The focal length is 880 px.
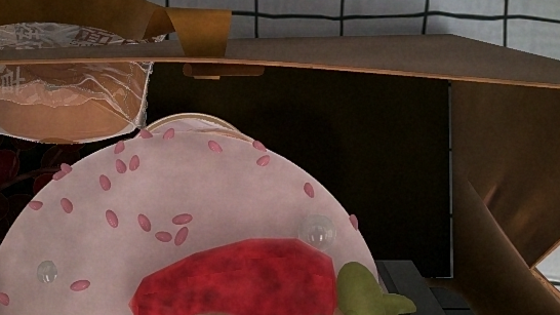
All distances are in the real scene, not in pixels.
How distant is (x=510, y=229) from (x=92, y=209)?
0.167 meters

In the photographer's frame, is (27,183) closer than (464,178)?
No

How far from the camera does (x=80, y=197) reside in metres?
0.136

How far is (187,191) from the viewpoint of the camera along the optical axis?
13.5 cm

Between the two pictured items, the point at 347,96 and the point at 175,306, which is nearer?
the point at 175,306

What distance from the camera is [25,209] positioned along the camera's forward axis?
142 millimetres

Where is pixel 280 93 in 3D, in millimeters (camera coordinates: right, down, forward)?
(0, -36, 502)

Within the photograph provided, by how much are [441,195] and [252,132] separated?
0.373ft

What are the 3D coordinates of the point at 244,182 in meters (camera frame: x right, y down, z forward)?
(-0.005, 0.004, 0.137)

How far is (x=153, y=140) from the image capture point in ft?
0.465

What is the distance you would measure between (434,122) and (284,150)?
0.285ft

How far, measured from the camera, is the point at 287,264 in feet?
0.398

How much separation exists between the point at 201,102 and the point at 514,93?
7.72 inches

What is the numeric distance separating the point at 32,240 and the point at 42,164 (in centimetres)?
35.5

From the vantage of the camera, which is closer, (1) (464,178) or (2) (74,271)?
(2) (74,271)

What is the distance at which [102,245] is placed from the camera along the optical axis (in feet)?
0.436

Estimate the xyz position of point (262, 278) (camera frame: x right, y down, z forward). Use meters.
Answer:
(-0.002, 0.016, 0.120)

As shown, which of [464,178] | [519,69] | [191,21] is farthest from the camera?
[464,178]

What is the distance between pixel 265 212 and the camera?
135 mm

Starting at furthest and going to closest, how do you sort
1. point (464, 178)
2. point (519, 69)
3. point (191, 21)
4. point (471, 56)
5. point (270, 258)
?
1. point (464, 178)
2. point (471, 56)
3. point (519, 69)
4. point (191, 21)
5. point (270, 258)

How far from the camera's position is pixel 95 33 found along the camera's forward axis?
0.472 m

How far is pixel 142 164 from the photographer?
0.450ft

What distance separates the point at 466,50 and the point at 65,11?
6.68 inches
